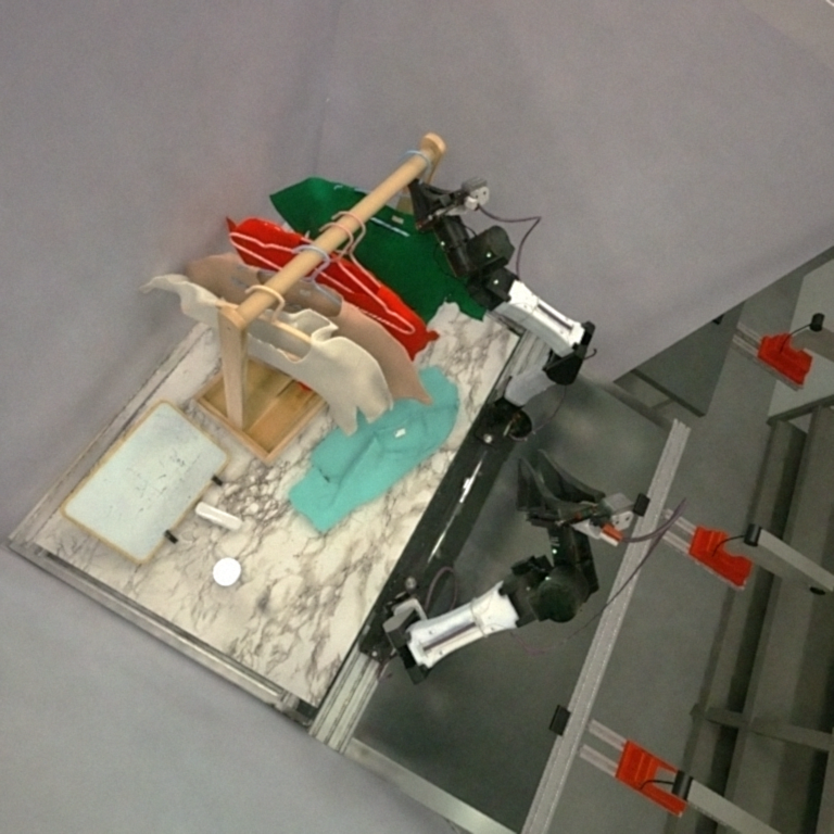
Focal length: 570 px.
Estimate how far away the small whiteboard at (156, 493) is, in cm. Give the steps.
True size ≈ 21.1 cm
Edge pixels: (109, 452), (183, 516)
Apparent size = √((183 − 109)² + (516 − 452)²) = 98 px
Distance from the camera = focal length × true size / apparent size = 570 × 21.1 / 98 = 122.7 cm
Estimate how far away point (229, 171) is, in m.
1.142
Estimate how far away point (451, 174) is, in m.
1.378
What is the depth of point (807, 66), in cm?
87.4
